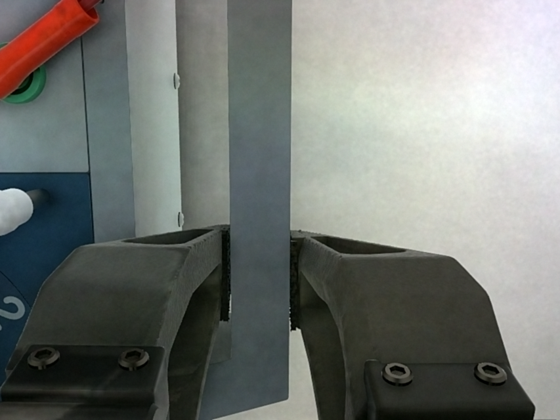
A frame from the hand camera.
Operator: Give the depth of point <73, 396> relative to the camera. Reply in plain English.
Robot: Maybe 6.1 centimetres.
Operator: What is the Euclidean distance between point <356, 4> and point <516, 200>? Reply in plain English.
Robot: That's roughly 10.4 centimetres.
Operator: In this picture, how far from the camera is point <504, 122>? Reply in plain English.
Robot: That's 21.5 centimetres.
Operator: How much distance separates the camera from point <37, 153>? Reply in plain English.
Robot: It's about 11.9 centimetres away.
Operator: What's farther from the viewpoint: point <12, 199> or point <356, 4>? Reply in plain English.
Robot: point <356, 4>
